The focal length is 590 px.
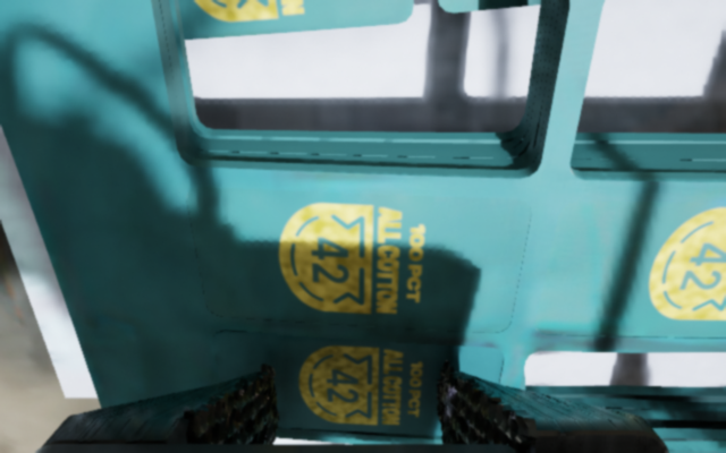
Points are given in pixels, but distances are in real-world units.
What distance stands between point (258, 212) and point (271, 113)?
2.28 inches

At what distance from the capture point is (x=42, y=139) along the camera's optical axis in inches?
5.15

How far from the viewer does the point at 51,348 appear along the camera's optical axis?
0.781ft

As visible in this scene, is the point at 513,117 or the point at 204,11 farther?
the point at 513,117

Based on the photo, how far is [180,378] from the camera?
171 mm

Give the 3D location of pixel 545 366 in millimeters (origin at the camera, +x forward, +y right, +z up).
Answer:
(246, 76, -59)

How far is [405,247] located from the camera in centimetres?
13.8

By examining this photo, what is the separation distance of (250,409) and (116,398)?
0.228ft

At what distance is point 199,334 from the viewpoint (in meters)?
0.16

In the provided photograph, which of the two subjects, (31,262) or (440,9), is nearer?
(440,9)

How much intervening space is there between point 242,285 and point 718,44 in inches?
6.09

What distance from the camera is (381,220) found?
0.14 meters

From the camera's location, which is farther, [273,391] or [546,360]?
[546,360]

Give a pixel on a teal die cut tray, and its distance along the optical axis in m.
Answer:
(106, 241), 0.145 m

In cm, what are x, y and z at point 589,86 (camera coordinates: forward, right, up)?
(18.0, 7.0, 4.3)

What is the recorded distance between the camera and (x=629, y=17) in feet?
0.56

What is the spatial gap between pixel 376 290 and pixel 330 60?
0.07 metres

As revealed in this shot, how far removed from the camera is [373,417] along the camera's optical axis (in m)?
0.17
